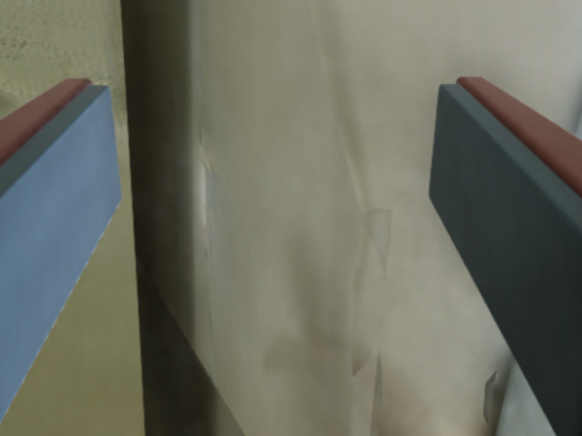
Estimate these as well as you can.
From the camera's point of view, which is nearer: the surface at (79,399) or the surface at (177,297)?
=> The surface at (79,399) is closer to the camera.
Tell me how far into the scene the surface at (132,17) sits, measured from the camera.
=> The depth is 36.8 centimetres.
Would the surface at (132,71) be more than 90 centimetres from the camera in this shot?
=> no
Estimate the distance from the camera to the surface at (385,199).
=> Roughly 15.8 centimetres from the viewpoint.
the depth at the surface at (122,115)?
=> Estimated at 24.1 centimetres.
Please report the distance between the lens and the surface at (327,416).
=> About 20.2 centimetres from the camera.
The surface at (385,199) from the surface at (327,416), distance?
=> It comes to 7.9 centimetres.
